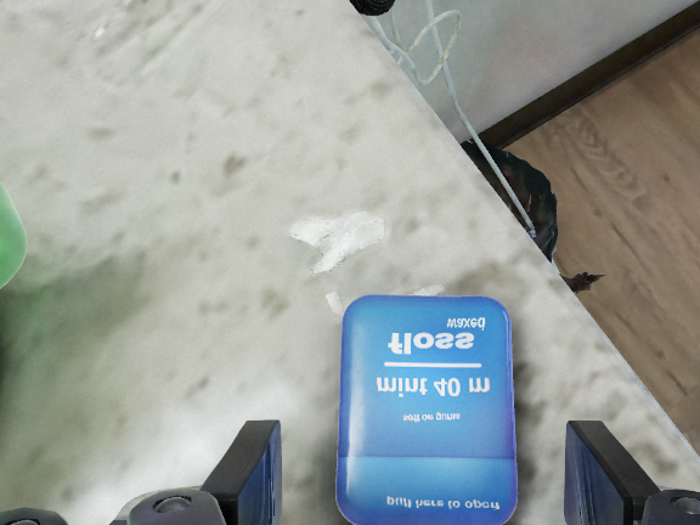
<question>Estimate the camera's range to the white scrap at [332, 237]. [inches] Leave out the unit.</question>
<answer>7.0</answer>
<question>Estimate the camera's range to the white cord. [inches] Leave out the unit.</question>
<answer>18.4</answer>
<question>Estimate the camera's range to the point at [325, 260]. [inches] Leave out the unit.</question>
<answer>6.9</answer>
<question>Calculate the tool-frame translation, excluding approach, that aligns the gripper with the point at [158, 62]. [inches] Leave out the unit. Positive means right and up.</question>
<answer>[-3.0, 3.7]</answer>
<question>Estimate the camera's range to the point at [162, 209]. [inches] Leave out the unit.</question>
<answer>7.2</answer>
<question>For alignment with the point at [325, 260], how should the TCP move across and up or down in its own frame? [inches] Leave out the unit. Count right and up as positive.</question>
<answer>[-1.0, 1.5]</answer>
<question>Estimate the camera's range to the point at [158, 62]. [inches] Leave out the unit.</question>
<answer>7.8</answer>
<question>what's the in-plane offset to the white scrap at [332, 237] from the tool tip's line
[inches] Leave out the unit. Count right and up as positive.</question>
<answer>[-0.9, 1.8]</answer>
